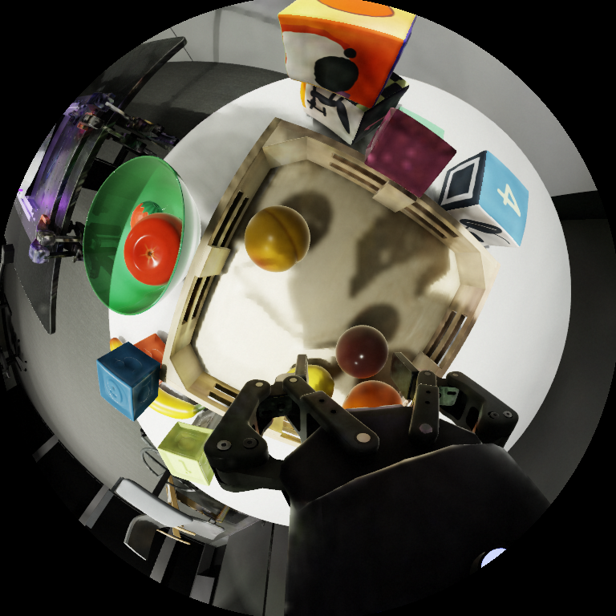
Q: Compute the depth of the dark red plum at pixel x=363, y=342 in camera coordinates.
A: Approximately 191 mm
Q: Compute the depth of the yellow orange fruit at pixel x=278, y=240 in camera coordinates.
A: Approximately 160 mm
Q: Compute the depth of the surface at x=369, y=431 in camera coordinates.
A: Approximately 67 mm
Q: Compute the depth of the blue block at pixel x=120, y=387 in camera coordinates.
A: Approximately 143 mm
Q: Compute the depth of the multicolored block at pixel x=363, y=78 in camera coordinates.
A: Approximately 84 mm
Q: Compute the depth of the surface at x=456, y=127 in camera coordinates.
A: Approximately 180 mm
